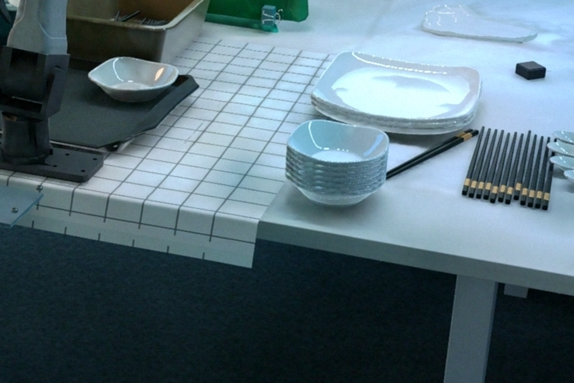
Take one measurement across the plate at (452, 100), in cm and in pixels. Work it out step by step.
Real size: about 24.1 cm
Opposite edges: (318, 78), (478, 100)
Size in the image = sqrt((478 - 318)^2 + (100 - 78)^2) = 162 px
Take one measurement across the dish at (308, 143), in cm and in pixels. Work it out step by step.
Real size: about 12.7 cm
Opposite edges: (288, 137), (386, 152)
Size in the image = sqrt((386 - 288)^2 + (152 - 137)^2) = 99 px
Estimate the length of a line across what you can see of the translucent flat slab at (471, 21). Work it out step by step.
Real size: about 19.9 cm
Opposite edges: (425, 16), (537, 30)
Size in the image = sqrt((537 - 425)^2 + (30 - 16)^2) = 113 px
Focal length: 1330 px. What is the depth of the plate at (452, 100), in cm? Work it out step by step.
Depth = focal length * real size / size in the image = 1330 * 24.1 / 162 = 197.9 cm
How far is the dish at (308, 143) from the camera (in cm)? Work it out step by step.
Depth = focal length * real size / size in the image = 1330 * 12.7 / 99 = 170.6 cm
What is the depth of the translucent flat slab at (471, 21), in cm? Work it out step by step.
Depth = focal length * real size / size in the image = 1330 * 19.9 / 113 = 234.2 cm
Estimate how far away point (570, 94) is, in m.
2.099
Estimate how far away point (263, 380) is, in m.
2.668
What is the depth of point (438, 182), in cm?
178.1
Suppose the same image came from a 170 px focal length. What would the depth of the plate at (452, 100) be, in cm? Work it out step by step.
Depth = focal length * real size / size in the image = 170 * 24.1 / 162 = 25.3 cm
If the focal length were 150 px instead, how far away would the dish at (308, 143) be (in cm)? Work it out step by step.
Depth = focal length * real size / size in the image = 150 * 12.7 / 99 = 19.2 cm
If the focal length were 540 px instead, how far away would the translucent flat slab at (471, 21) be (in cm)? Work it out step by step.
Depth = focal length * real size / size in the image = 540 * 19.9 / 113 = 95.1 cm
